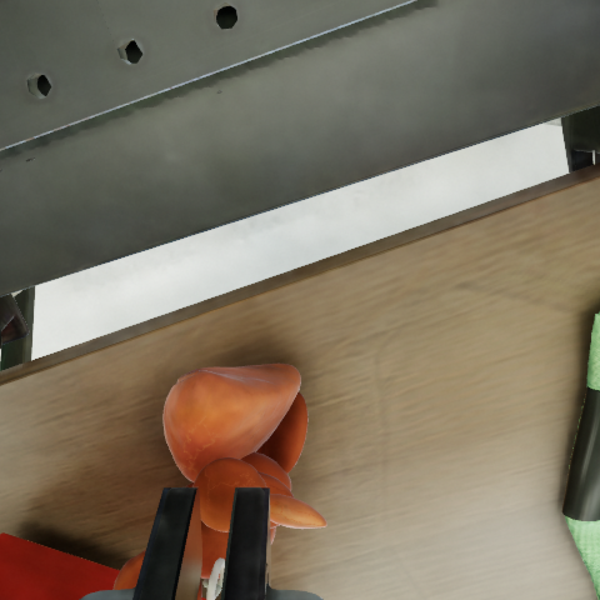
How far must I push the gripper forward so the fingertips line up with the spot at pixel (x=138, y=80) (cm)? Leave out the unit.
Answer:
5.5
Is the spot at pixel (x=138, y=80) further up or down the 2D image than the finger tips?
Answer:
up
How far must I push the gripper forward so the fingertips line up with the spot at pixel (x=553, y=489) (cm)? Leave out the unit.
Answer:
7.4
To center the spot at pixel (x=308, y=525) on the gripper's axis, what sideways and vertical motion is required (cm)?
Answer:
right: 2.1; down: 1.8
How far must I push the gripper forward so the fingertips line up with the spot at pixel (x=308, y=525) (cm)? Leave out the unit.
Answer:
2.2
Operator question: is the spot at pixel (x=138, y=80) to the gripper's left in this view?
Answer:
yep
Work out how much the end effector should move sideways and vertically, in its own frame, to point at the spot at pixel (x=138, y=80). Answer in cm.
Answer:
left: 2.3; up: 9.2
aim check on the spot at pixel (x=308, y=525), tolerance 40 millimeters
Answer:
yep
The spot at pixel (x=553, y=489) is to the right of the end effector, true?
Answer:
yep
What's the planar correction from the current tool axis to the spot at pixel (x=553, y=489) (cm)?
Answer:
right: 10.9; down: 4.5
